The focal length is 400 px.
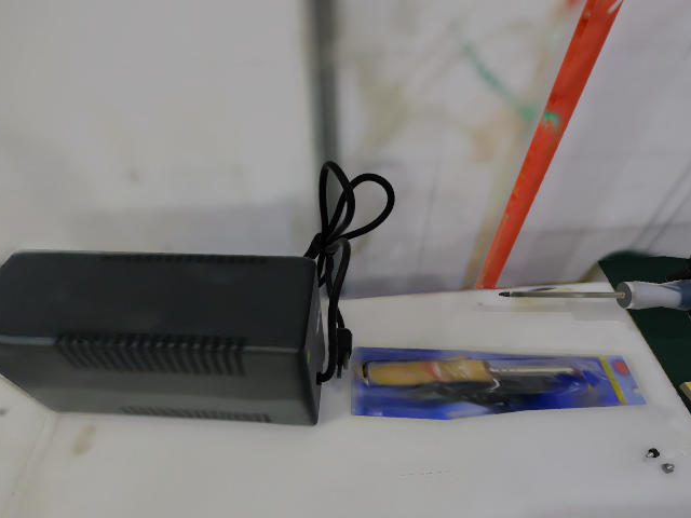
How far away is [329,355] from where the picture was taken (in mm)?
343

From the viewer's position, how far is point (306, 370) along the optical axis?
0.985 feet

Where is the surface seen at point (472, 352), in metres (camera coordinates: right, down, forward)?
(0.136, 0.100, 0.428)

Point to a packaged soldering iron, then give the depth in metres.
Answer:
(552, 381), 0.387 metres

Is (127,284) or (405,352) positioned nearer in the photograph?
(127,284)

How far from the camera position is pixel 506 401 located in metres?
0.391

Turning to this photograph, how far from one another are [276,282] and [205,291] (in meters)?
0.056

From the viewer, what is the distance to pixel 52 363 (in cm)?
31.0

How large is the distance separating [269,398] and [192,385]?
6.4 cm

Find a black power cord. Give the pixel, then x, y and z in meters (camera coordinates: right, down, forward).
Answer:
[341, 273], at (-0.003, 0.012, 0.326)

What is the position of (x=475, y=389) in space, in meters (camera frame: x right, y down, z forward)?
(0.127, 0.127, 0.390)

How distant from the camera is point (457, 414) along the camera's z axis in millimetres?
383

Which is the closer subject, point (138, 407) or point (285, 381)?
point (285, 381)

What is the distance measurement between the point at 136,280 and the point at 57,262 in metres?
0.079

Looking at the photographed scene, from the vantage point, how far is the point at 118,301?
306 mm

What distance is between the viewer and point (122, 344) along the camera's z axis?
0.927 feet

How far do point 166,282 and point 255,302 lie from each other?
79 millimetres

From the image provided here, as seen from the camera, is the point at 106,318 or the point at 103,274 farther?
the point at 103,274

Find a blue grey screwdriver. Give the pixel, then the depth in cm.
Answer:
(686,288), 38.6 cm

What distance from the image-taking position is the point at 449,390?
39.3 cm
